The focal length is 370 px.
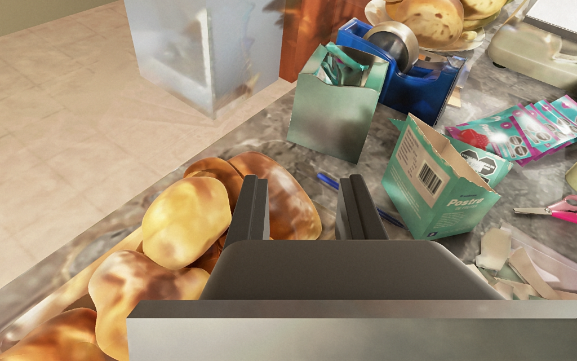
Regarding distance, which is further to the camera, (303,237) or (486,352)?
(303,237)

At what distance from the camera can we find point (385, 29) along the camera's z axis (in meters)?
0.587

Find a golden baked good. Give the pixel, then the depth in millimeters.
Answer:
(193, 202), 336 millimeters

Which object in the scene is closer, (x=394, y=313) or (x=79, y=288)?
(x=394, y=313)

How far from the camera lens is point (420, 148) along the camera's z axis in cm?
41.8

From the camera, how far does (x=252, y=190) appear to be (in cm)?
10.7

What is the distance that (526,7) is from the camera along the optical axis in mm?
753

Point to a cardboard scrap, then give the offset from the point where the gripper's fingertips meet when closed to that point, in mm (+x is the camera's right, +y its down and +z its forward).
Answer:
(520, 254), offset (283, 84, 337)

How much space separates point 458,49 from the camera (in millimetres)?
794

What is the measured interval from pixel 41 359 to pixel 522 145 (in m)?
0.657

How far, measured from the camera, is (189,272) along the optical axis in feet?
1.070

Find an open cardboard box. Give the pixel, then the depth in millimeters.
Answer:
(434, 208), 419 millimeters

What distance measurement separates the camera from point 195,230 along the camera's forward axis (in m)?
0.320

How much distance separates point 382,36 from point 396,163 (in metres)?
0.255

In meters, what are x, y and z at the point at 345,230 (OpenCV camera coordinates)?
(0.016, 0.014, 0.102)

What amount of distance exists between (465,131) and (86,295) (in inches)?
23.03

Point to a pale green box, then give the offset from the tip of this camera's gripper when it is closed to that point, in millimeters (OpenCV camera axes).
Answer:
(348,115), offset (74, -94, 364)

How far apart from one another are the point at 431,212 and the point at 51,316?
1.347ft

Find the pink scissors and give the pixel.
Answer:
(556, 209)

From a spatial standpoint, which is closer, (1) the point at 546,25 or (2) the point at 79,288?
(2) the point at 79,288

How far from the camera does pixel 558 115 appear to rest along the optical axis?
634 mm

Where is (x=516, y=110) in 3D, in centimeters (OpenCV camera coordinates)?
(39.1, -12.0, 63.2)
